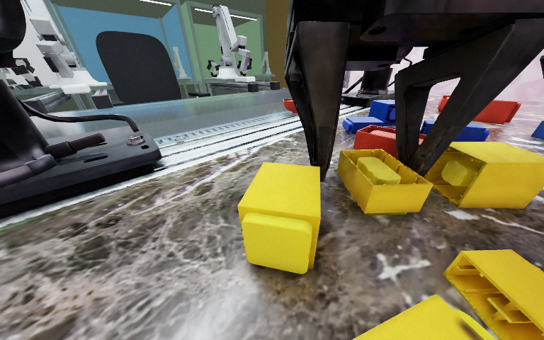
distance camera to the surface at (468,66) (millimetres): 79
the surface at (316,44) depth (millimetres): 69
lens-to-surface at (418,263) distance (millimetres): 78
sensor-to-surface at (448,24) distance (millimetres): 70
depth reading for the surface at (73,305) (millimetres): 67
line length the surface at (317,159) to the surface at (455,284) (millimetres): 77
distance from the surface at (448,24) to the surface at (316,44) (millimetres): 55
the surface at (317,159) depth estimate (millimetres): 100
